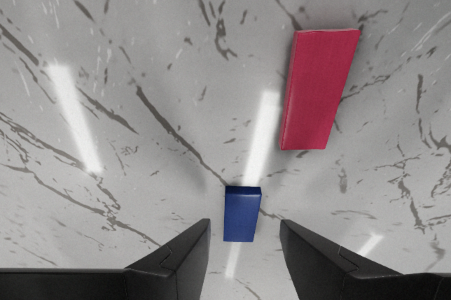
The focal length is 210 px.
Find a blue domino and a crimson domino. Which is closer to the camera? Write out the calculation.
Blue domino: pixel (245, 199), depth ~ 11.3 cm
Crimson domino: pixel (330, 54), depth ~ 7.0 cm
Depths: 7.0 < 11.3
Answer: crimson domino
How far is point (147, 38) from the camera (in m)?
0.073
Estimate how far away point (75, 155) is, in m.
0.104
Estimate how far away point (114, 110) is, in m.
0.089
